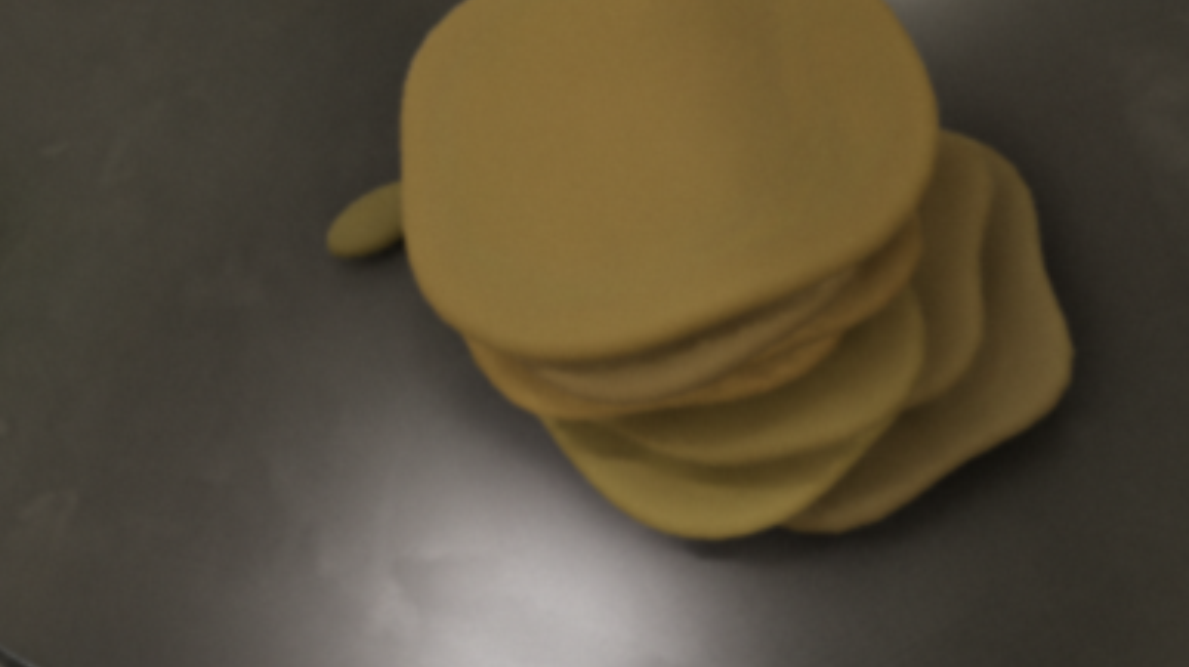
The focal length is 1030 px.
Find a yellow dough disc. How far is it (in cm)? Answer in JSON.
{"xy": [705, 140], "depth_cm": 13.9}
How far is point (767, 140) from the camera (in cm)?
13.6
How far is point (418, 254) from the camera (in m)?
0.143
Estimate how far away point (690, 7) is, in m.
0.149
